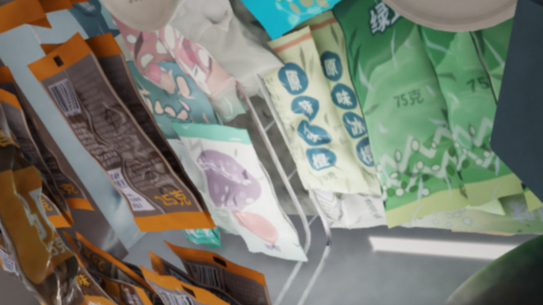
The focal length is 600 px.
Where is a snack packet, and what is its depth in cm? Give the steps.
Position in the image: (133, 154)
Edges: (53, 50), (178, 229)
Apparent span = sqrt((178 - 53)**2 + (229 - 50)**2) = 218 px
Actual span ~ 11.4 cm
Distance from the camera = focal length * actual span / apparent span = 600 * 11.4 / 218 = 31.4 cm
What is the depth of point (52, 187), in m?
0.42
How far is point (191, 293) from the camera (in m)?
0.33
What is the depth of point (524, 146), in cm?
7.9
